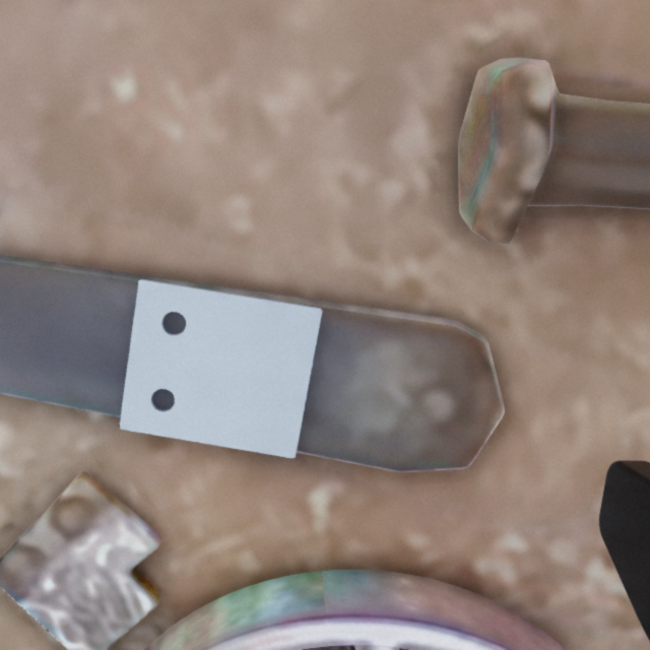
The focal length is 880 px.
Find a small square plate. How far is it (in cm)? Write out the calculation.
Pixel: (242, 382)
Edge pixels: (129, 353), (308, 383)
Span in pixels = √((308 - 129)² + (383 - 353)²) = 181 px
Physical span ≈ 4.2 cm
Distance from the camera = focal length · physical span / span in pixels = 880 · 4.2 / 181 = 20.4 cm
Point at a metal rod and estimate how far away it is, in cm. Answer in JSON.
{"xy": [629, 156], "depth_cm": 16.9}
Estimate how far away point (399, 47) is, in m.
0.193
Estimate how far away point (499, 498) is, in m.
0.214
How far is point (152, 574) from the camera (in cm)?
22.6
